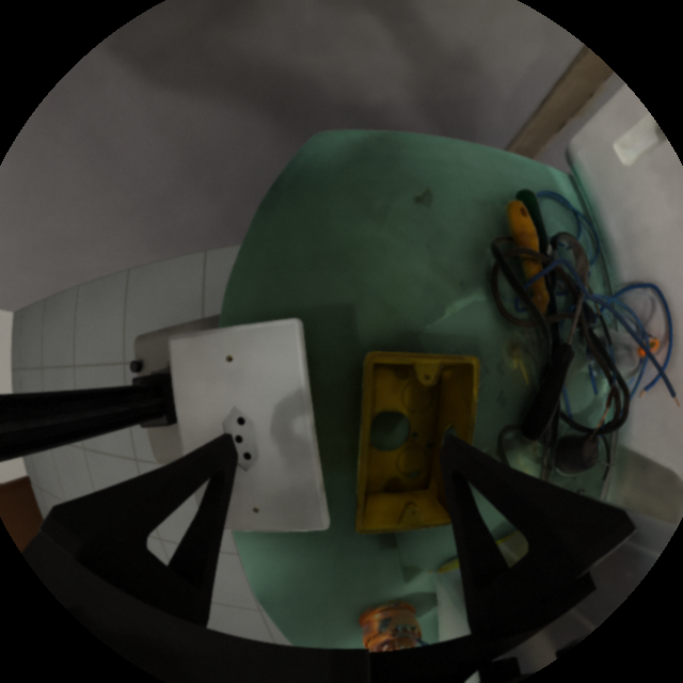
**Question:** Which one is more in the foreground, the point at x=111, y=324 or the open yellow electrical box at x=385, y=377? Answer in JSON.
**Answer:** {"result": "open yellow electrical box at x=385, y=377"}

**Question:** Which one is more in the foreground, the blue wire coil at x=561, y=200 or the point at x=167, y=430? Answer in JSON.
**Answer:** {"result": "blue wire coil at x=561, y=200"}

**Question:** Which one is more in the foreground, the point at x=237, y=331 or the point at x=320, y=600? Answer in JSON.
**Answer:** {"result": "point at x=237, y=331"}

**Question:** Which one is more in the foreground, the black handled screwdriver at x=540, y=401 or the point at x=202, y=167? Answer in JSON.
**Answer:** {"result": "black handled screwdriver at x=540, y=401"}

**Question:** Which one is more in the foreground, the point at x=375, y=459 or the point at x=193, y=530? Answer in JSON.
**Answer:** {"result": "point at x=193, y=530"}

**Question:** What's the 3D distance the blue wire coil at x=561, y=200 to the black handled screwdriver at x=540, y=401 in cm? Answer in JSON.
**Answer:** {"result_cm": 22.6}

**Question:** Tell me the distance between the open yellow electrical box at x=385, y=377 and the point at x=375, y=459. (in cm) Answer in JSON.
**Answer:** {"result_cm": 5.9}

